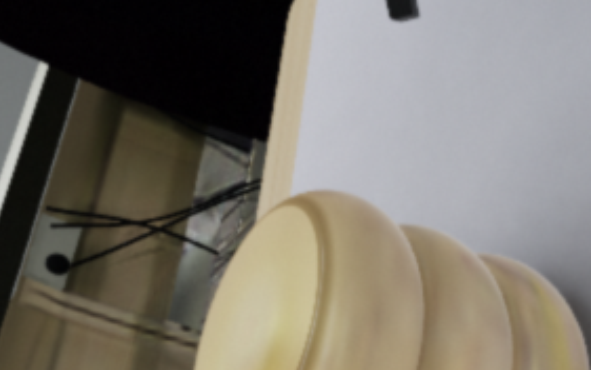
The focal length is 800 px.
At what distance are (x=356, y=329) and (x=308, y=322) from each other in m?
0.01

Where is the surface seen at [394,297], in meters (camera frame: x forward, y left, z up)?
(0.221, -0.027, -0.031)

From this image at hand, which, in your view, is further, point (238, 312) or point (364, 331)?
point (238, 312)

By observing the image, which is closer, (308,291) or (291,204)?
(308,291)

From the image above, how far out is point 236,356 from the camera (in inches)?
10.05

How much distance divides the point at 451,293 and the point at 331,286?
0.04 meters

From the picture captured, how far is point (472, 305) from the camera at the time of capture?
236mm

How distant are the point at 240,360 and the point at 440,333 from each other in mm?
63

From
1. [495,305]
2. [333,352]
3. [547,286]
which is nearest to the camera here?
[333,352]

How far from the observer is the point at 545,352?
0.24 m

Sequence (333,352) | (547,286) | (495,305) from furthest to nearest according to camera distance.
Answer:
(547,286) > (495,305) > (333,352)

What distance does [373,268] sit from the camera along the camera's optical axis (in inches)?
8.80

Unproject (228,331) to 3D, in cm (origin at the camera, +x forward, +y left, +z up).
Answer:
(27.0, 2.3, -5.0)

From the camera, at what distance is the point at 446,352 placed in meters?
0.23

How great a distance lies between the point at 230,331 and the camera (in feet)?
0.88

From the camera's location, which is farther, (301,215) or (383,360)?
(301,215)

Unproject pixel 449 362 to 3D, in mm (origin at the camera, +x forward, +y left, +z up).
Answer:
(226, -43, -49)

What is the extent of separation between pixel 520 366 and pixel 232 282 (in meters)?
0.10

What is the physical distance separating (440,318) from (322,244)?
0.130 ft

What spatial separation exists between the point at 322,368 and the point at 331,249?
35mm

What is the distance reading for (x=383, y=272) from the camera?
22.4 cm

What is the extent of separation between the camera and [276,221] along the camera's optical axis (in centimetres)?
26.6

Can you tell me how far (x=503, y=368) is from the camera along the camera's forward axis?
0.768ft
